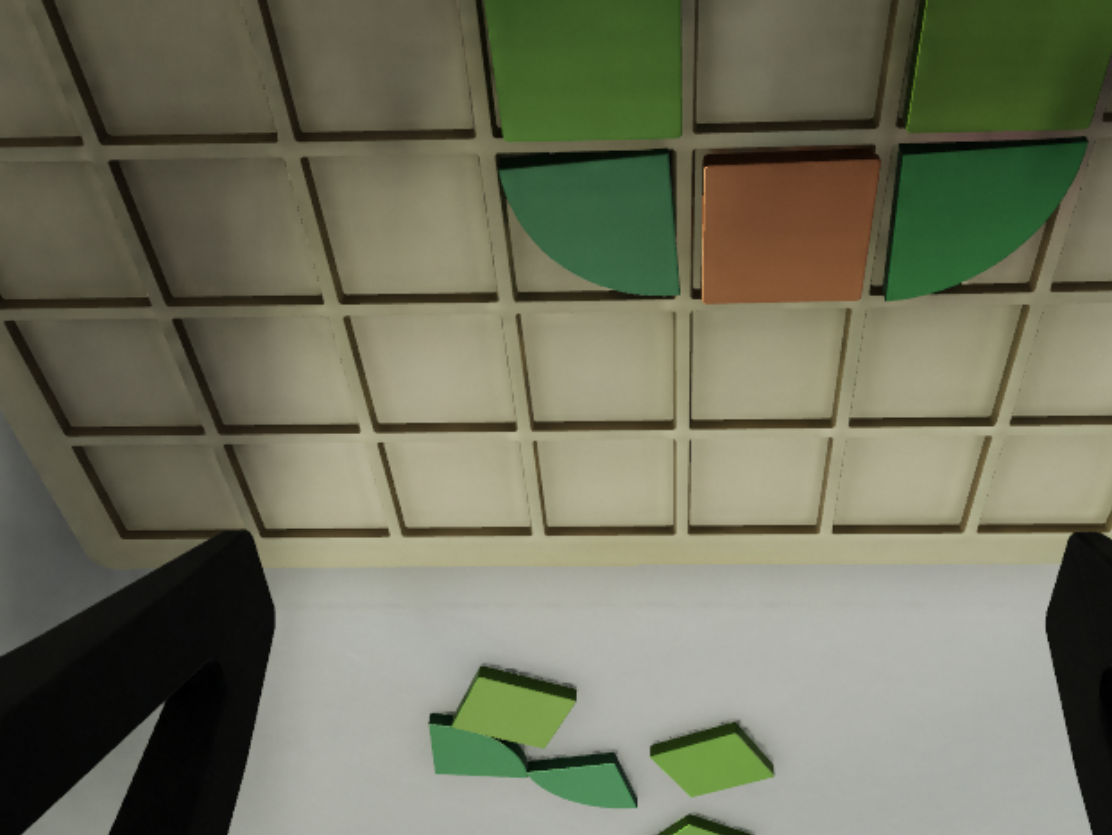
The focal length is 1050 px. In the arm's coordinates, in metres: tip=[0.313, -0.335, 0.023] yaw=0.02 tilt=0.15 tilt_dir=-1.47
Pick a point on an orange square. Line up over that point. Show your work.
Orange square: at (828, 206)
Where the gripper would land: (650, 249)
Offset right in the picture: about 0.027 m
Offset up in the picture: about 0.007 m
Picture right, in the arm's axes = (cos(yaw), sin(yaw)) = (cos(0.02), sin(0.02)) = (1.000, 0.020)
Picture up, in the arm's axes = (-sin(yaw), cos(yaw)) = (-0.020, 1.000)
Move = offset right * picture right + offset up * picture up = 0.027 * (1.000, 0.020) + 0.007 * (-0.020, 1.000) = (0.027, 0.008) m
Target = tip + move = (0.313, -0.335) + (0.027, 0.008) = (0.340, -0.327) m
Distance to move = sqrt(0.027^2 + 0.008^2) = 0.028 m
Lined up before the move (within 0.02 m)? 0.028 >= 0.02, so no
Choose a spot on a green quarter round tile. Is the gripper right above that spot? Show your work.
Green quarter round tile: at (632, 212)
Where the gripper would land: (650, 249)
Offset right in the picture: about -0.002 m
Offset up in the picture: about 0.007 m
Picture right, in the arm's axes = (cos(yaw), sin(yaw)) = (cos(0.02), sin(0.02)) = (1.000, 0.020)
Picture up, in the arm's axes = (-sin(yaw), cos(yaw)) = (-0.020, 1.000)
Move = offset right * picture right + offset up * picture up = -0.002 * (1.000, 0.020) + 0.007 * (-0.020, 1.000) = (-0.002, 0.007) m
Target = tip + move = (0.313, -0.335) + (-0.002, 0.007) = (0.311, -0.328) m
Distance to move = sqrt((-0.002)^2 + 0.007^2) = 0.007 m
Lined up (within 0.02 m)? 0.007 < 0.02, so yes
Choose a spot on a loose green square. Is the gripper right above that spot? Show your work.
Loose green square: at (699, 764)
Where the gripper would land: (650, 249)
Offset right in the picture: about 0.012 m
Offset up in the picture: about -0.167 m
Picture right, in the arm's axes = (cos(yaw), sin(yaw)) = (cos(0.02), sin(0.02)) = (1.000, 0.020)
Picture up, in the arm's axes = (-sin(yaw), cos(yaw)) = (-0.020, 1.000)
Move = offset right * picture right + offset up * picture up = 0.012 * (1.000, 0.020) + (-0.167) * (-0.020, 1.000) = (0.015, -0.167) m
Target = tip + move = (0.313, -0.335) + (0.015, -0.167) = (0.328, -0.502) m
Distance to move = sqrt(0.015^2 + (-0.167)^2) = 0.168 m
Lined up (within 0.02 m)? 0.168 >= 0.02, so no
